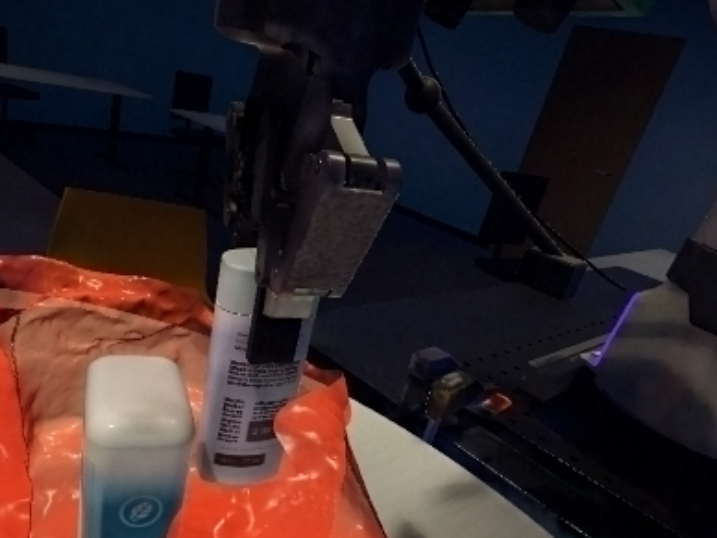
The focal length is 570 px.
For the small container at (130, 426) and the spot at (418, 84), which is farther from the camera? Answer in a sentence.

Measured from the camera, the farther of the small container at (130, 426) and the spot at (418, 84) is the spot at (418, 84).

Give me the depth of the spot at (594, 527). Answer in a sentence.

The range from the camera to the spot at (594, 527) is 38 centimetres.

How much further away from here is the spot at (584, 444) than the spot at (161, 444)? Answer in a sentence.

The spot at (584, 444) is farther from the camera than the spot at (161, 444) by 27 centimetres.

Estimate the camera's range to the spot at (431, 535). Answer in a sentence.

The distance between the lens and the spot at (431, 535) is 32 centimetres.

Camera-to-spot at (172, 413) range? Answer in a sentence.

The z-distance from the camera to the spot at (172, 413) is 20 centimetres.

Report the depth value at the spot at (664, 398). Answer in a sentence.

From the look of it, the spot at (664, 398) is 47 centimetres from the camera.

Give an estimate of the distance between the spot at (594, 527) and the spot at (161, 444). Answer in a sentence.

The estimated distance from the spot at (161, 444) to the spot at (594, 527) is 31 centimetres.

